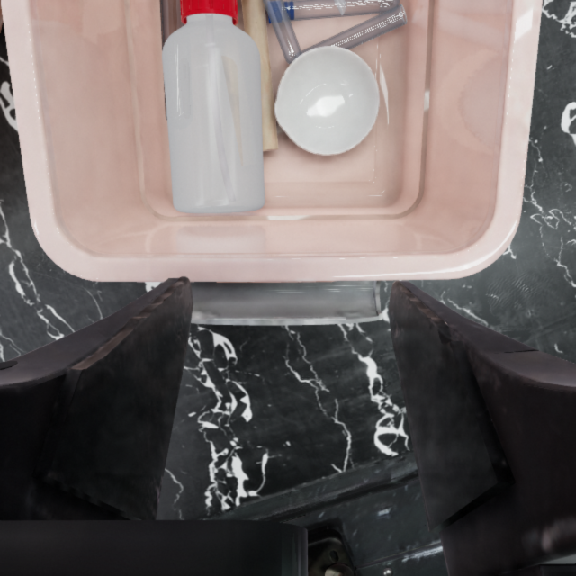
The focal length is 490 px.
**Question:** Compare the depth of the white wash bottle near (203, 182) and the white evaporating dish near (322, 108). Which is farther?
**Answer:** white evaporating dish

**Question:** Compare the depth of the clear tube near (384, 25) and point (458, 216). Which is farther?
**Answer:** clear tube near (384, 25)

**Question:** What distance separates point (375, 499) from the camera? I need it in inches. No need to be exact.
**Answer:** 16

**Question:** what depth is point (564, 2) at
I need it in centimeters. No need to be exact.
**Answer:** 32

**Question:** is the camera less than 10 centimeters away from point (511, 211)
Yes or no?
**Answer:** no

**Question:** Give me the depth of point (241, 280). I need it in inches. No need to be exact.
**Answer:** 9

